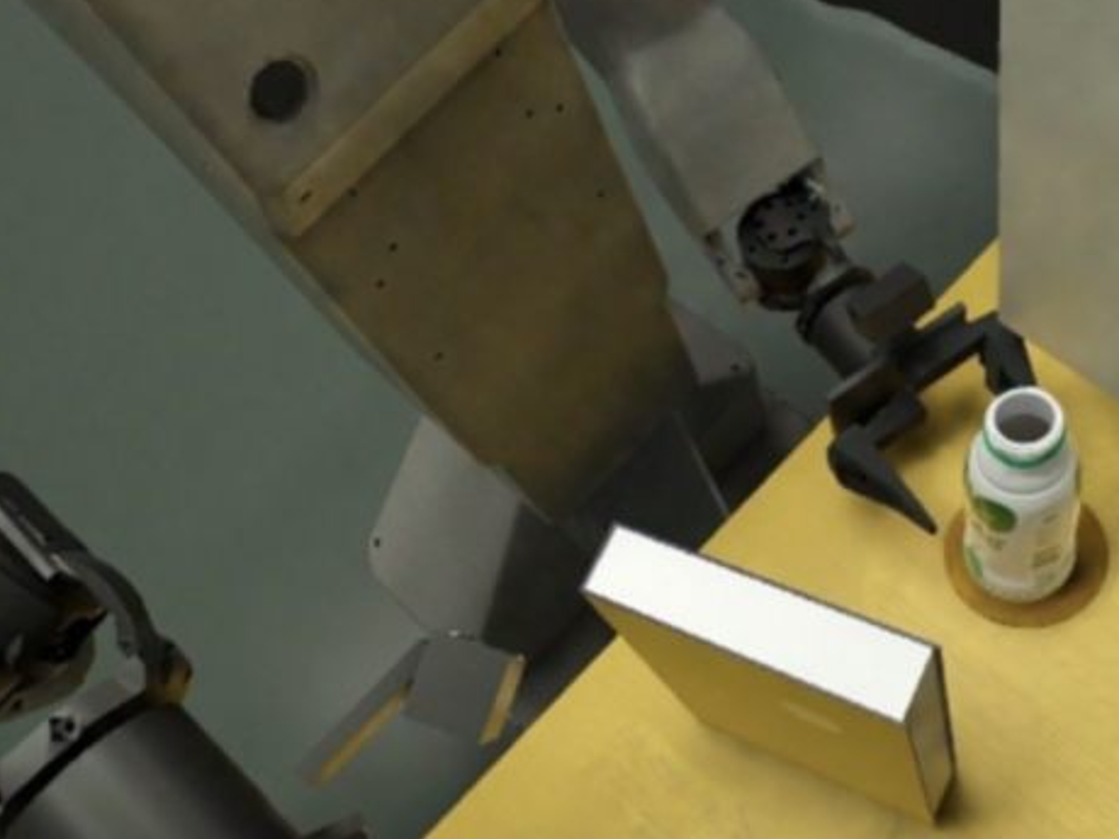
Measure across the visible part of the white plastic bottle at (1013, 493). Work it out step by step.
Actual size ~ 6.1 cm
Edges: (963, 493), (1082, 493)
Apparent size = 1082 - 963 = 119 px
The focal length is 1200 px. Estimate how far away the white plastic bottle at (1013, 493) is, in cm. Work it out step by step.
Distance = focal length * actual size / apparent size = 1200 * 6.1 / 119 = 61.5 cm
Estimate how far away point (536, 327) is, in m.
0.74
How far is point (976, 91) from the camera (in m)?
1.84
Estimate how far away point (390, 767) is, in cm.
167.2
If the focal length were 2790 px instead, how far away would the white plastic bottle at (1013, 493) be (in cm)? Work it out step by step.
Distance = focal length * actual size / apparent size = 2790 * 6.1 / 119 = 143.0 cm
